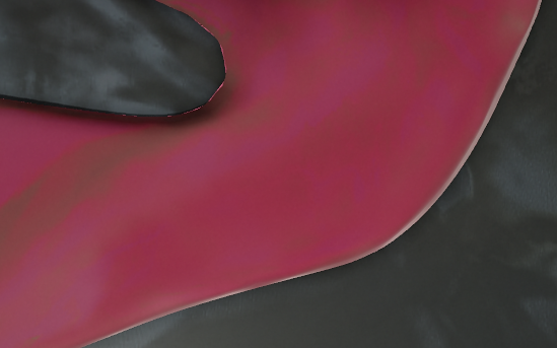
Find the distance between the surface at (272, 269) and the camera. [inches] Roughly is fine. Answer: 14
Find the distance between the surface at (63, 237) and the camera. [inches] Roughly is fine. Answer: 13
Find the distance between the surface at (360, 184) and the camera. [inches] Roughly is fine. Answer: 15
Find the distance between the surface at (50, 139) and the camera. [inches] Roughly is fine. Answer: 13
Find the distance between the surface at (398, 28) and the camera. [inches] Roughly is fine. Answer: 15
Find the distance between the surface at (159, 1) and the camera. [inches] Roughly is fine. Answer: 14
